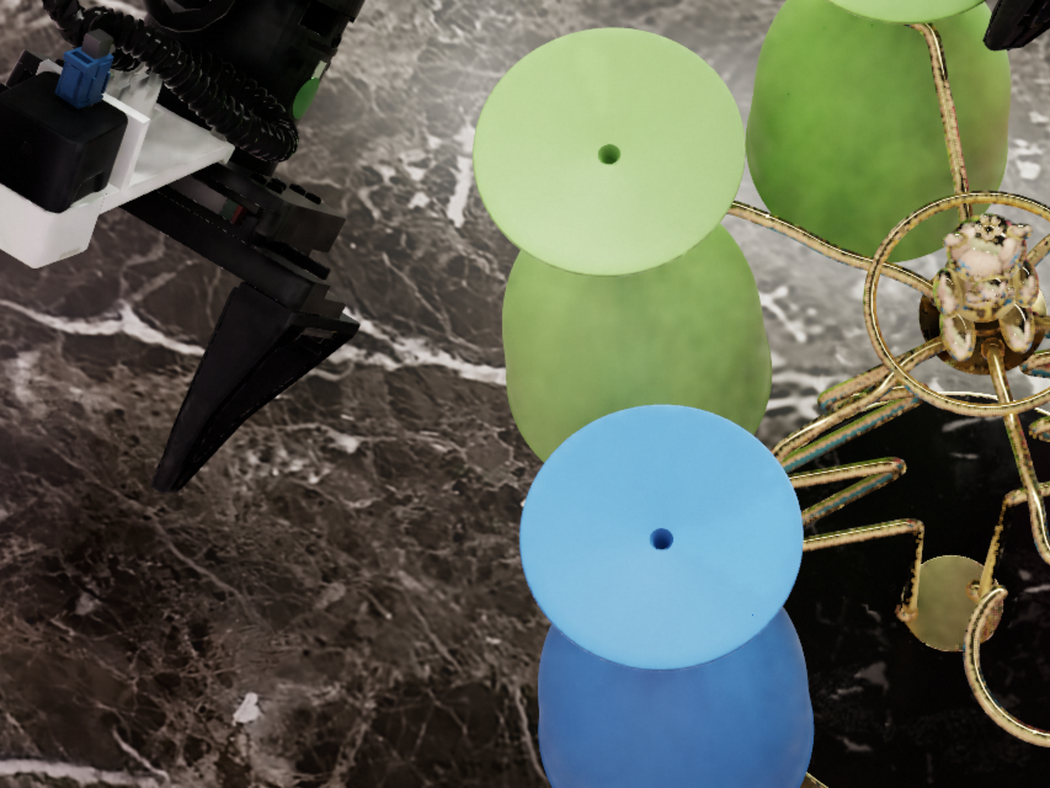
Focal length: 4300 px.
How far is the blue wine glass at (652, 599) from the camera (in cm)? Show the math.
Physical size ≈ 6.6 cm
Endpoints: (539, 606), (790, 592)
Size in pixels = √((790 − 539)² + (606 − 592)²) = 251 px
Depth = focal length × physical size / size in pixels = 4300 × 6.6 / 251 = 113.1 cm
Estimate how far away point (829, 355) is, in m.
1.487
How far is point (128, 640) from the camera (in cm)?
146.1
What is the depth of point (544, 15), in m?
1.541
